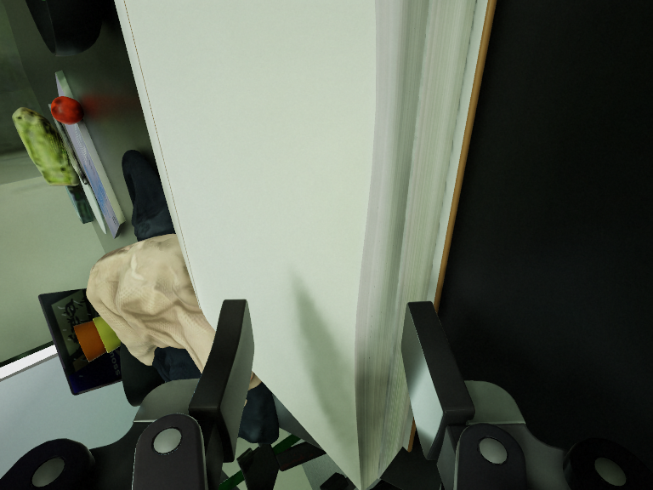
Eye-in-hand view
the orange-red cup at x=95, y=348 z distance from camera	74.1 centimeters
measured distance the small red fruit at x=63, y=112 to the thin flat slab at x=65, y=135	45.9 centimeters
range the orange-red cup at x=95, y=348 to the surface at x=153, y=88	71.3 centimeters
the thin flat slab at x=65, y=135-the small red fruit at x=63, y=112 closer to camera	The small red fruit
the teal rectangular block at x=82, y=207 depth from viewpoint	132.4 centimeters
the white plate at x=104, y=228 z distance from camera	110.1 centimeters
